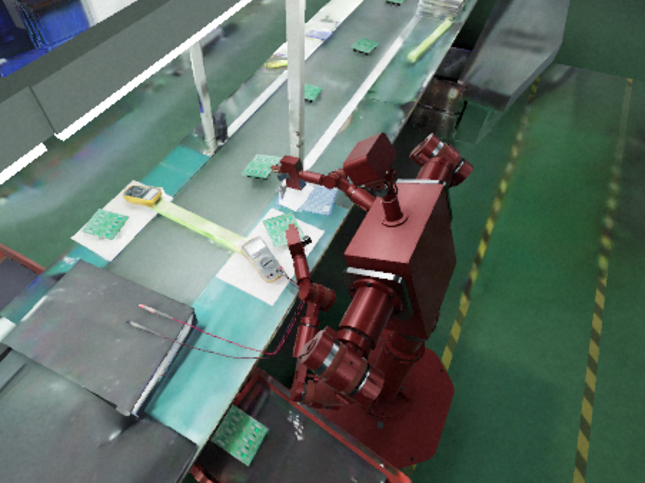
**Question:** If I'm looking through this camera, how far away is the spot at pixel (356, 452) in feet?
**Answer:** 4.6 ft.

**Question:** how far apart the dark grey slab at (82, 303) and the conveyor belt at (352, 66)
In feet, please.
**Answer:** 6.5 ft.

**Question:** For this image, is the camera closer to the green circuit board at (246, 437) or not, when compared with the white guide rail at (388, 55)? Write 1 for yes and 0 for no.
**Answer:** 1

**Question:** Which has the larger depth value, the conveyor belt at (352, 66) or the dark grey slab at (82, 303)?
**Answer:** The conveyor belt.

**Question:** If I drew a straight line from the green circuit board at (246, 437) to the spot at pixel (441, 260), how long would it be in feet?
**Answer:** 2.8 ft.

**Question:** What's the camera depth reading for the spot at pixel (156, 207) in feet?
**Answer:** 5.5 ft.

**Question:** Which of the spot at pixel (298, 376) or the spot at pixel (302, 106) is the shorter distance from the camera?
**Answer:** The spot at pixel (298, 376).

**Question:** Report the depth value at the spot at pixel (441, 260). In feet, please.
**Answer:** 3.8 ft.

